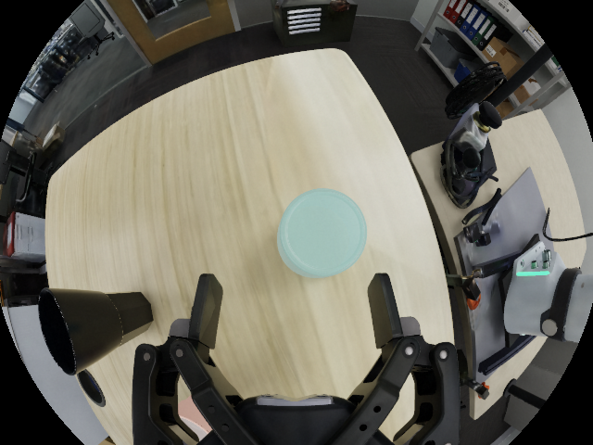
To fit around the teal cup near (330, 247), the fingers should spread 5.6 centimeters.
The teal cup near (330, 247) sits 12.8 centimeters from the camera.
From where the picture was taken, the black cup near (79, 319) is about 8.8 centimeters away.
